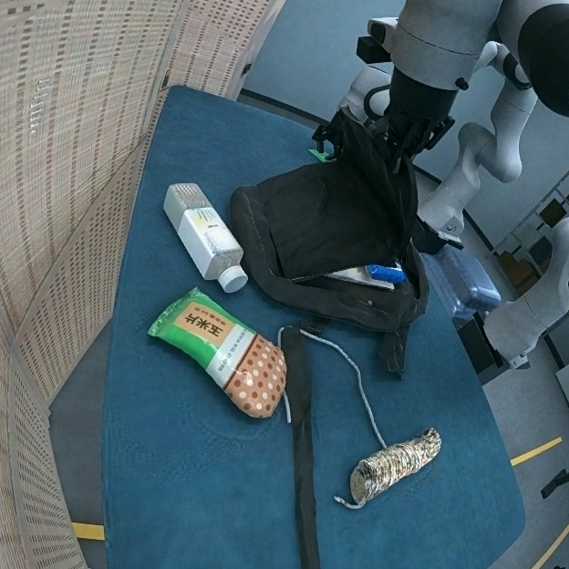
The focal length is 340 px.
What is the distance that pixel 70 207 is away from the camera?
0.553m

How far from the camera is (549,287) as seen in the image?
0.626m

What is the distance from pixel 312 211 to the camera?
1.936 ft

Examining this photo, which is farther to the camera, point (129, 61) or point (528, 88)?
point (528, 88)

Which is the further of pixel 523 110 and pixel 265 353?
pixel 523 110

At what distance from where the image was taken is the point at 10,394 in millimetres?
437

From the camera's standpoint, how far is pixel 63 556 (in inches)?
15.59

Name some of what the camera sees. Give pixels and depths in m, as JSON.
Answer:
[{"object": "black backpack", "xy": [287, 234], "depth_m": 0.572}, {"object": "plastic bottle", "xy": [195, 215], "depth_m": 0.471}]

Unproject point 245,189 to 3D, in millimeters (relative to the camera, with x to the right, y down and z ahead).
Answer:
(-72, -178, 607)

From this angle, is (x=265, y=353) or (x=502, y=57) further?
(x=502, y=57)

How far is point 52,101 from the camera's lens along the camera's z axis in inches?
13.86

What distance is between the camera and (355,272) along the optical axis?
62.7cm

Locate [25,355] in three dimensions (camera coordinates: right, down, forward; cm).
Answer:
(-58.2, 14.6, 58.5)

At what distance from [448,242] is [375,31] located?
0.925 metres

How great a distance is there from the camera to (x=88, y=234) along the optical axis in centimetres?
68.0

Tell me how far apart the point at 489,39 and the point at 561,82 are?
107mm

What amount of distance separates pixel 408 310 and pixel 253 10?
41.18 inches

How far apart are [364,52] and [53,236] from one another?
0.601 m
